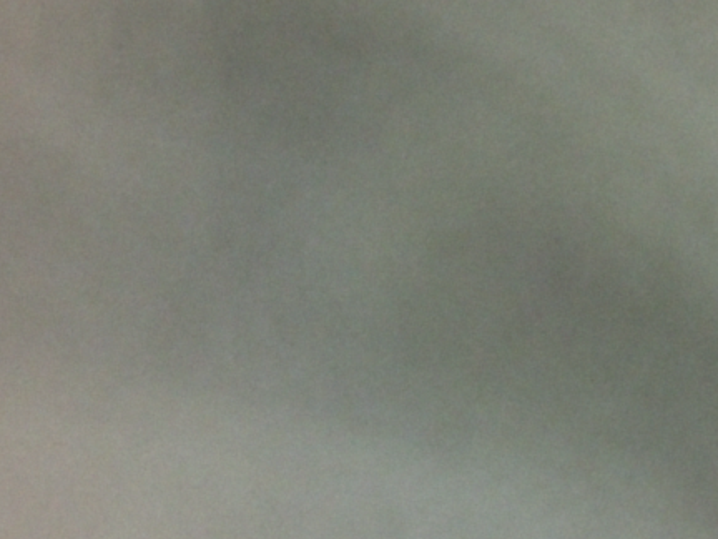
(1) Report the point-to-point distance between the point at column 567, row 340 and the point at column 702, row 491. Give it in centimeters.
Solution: approx. 1.7 cm
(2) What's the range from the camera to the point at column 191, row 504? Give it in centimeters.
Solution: approx. 13.7 cm
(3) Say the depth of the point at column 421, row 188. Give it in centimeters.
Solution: approx. 13.1 cm
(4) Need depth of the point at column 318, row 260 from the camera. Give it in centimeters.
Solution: approx. 13.3 cm
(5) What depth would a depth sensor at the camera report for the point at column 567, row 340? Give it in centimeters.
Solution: approx. 13.3 cm
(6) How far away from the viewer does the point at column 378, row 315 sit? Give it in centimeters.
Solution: approx. 13.3 cm
